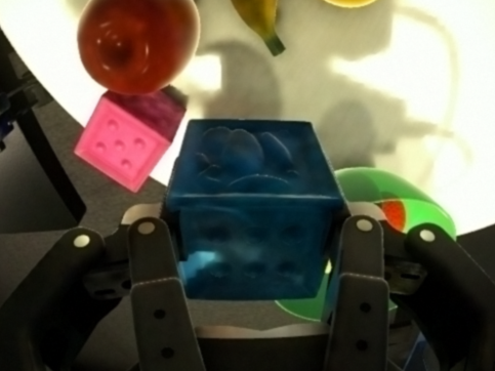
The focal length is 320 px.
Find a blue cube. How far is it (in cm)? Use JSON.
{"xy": [260, 239], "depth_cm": 10.0}
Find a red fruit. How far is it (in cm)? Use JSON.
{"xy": [145, 11], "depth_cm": 14.3}
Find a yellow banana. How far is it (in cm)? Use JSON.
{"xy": [255, 1], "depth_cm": 17.1}
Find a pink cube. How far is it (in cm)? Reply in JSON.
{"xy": [108, 146], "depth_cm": 20.3}
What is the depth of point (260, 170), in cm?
10.9
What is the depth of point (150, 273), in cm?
7.0
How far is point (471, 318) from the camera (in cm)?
5.6
